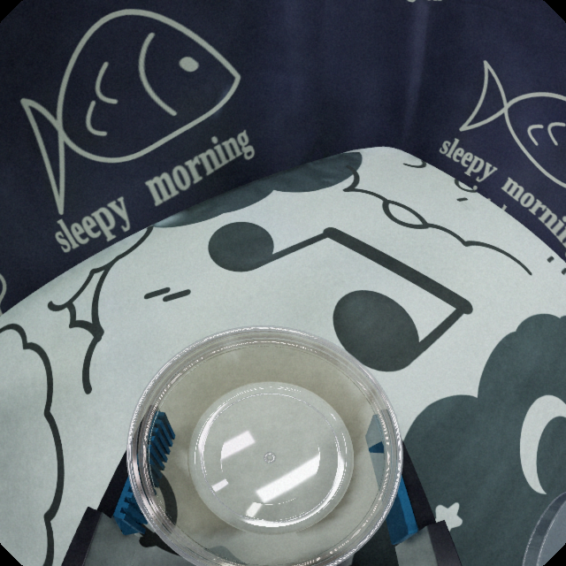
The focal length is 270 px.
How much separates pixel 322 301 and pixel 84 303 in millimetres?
211

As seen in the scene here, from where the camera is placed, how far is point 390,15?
0.218 metres

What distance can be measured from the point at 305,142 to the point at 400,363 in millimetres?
323

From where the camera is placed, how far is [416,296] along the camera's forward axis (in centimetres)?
18.9

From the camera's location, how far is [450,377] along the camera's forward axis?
14.5cm

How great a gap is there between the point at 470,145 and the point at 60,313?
1.765 ft

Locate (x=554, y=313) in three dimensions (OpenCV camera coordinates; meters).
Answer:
(0.274, 0.031, 0.165)

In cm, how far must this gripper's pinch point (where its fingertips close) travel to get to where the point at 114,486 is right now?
6.0

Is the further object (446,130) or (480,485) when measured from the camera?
(446,130)

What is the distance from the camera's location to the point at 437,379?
0.478ft

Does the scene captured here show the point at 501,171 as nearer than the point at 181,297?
No

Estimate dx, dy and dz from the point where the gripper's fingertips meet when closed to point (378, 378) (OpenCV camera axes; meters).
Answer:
(0.065, 0.003, 0.061)

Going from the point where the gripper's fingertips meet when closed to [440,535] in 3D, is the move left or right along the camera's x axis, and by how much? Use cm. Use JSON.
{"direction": "right", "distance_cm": 4.6}

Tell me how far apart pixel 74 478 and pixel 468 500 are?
0.248 metres

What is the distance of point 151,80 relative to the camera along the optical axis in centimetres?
15.1

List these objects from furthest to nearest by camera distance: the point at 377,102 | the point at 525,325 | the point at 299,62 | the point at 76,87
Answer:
the point at 377,102, the point at 299,62, the point at 525,325, the point at 76,87

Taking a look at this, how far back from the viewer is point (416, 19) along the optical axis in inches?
8.61

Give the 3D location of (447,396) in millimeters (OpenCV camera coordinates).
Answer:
(106, 73, 137)

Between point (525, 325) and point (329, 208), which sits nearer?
point (525, 325)

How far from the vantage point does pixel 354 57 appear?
263 mm

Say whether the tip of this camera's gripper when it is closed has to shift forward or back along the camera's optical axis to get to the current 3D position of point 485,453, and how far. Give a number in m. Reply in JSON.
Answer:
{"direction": "forward", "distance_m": 0.017}

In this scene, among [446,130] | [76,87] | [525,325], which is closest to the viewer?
[76,87]

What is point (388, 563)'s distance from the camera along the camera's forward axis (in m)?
0.075

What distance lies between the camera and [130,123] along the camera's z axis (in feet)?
0.550

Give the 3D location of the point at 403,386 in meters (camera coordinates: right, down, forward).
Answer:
(0.076, 0.065, 0.146)

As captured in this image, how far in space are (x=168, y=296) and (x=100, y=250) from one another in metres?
0.125

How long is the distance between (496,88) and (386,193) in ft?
0.744
